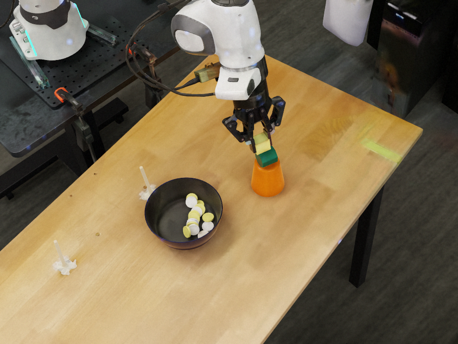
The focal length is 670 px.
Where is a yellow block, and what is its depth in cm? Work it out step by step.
Location: (264, 145)
Edges: (260, 133), (263, 152)
Size in the image = √((263 - 260)² + (152 - 133)²) = 19 px
Real size ≈ 4.1 cm
Distance from the camera = focal length · real size / size in the image = 670 · 4.1 / 19 = 144.6 cm
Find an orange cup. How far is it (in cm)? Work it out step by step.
Location: (264, 177)
Edges: (251, 178), (283, 176)
Size in the image = √((283 - 251)² + (178 - 176)²) = 32 px
Real size ≈ 7.1 cm
Distance from the camera = focal length · real size / size in the image = 670 · 7.1 / 32 = 148.7 cm
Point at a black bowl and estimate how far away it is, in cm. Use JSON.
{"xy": [174, 214], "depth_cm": 152.1}
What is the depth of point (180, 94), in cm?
132.7
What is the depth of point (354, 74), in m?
2.798
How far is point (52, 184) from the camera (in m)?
2.549
